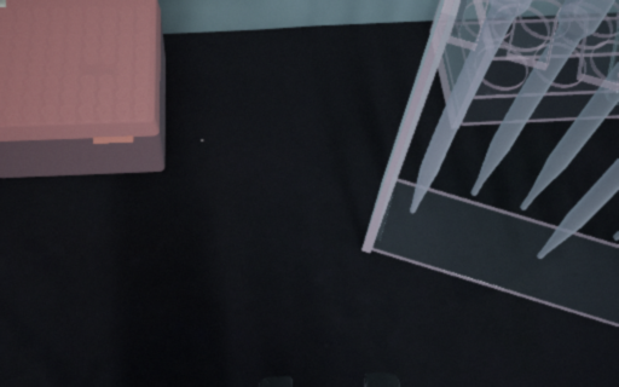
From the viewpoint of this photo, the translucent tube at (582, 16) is 22.2 centimetres away.
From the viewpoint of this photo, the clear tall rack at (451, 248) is 38.2 centimetres away.
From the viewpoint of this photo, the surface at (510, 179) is 41.8 centimetres away.
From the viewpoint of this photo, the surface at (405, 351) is 36.7 centimetres away.
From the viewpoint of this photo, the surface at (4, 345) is 35.4 centimetres away.
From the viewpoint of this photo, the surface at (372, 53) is 45.3 centimetres away.
